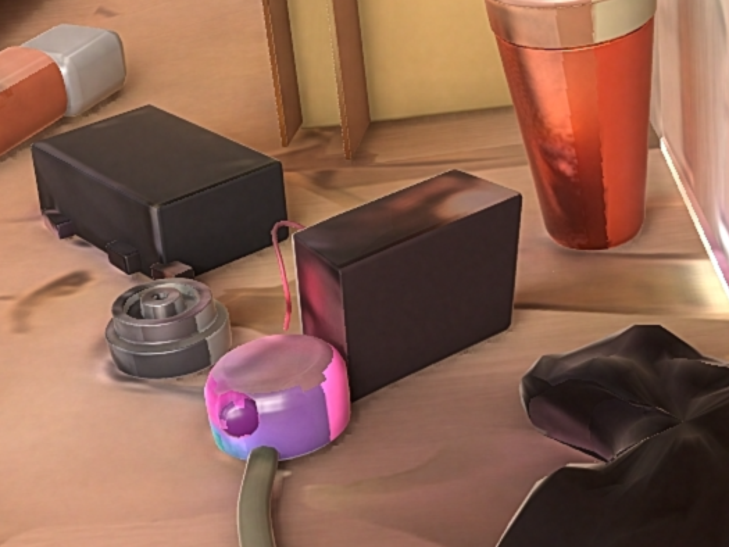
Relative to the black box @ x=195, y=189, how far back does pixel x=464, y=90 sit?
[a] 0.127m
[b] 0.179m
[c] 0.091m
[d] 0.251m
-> [b] 0.179m
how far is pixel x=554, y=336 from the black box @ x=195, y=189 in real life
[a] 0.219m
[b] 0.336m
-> [a] 0.219m
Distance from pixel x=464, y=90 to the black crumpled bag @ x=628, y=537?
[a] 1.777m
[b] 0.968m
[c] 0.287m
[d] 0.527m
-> [d] 0.527m
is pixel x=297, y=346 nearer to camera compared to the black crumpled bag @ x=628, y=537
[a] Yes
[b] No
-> [b] No
